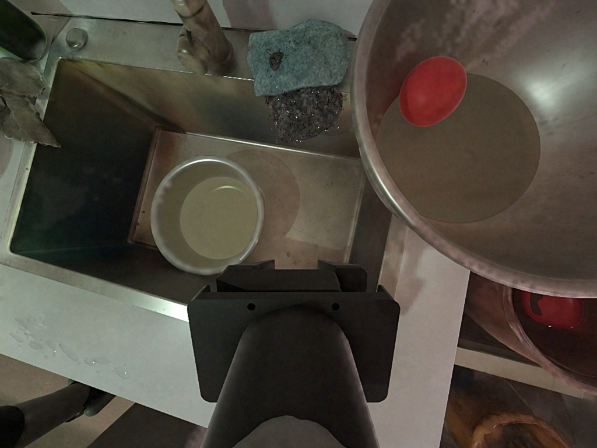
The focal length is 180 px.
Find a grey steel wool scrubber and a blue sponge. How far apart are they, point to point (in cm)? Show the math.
Grey steel wool scrubber: pixel (316, 103), depth ~ 25.6 cm
Blue sponge: pixel (299, 65), depth ~ 23.6 cm
Difference in the image plane ~ 4.3 cm
Depth difference = 25.6 - 23.6 = 2.0 cm
Total distance = sqrt(difference in the image plane**2 + depth difference**2) = sqrt(4.3**2 + 2.0**2) = 4.7 cm
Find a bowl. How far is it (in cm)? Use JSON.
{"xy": [211, 213], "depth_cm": 44.6}
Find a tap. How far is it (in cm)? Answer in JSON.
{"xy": [196, 62], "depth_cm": 24.4}
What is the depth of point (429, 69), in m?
0.194
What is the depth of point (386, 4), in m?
0.142
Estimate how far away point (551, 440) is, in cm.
72.8
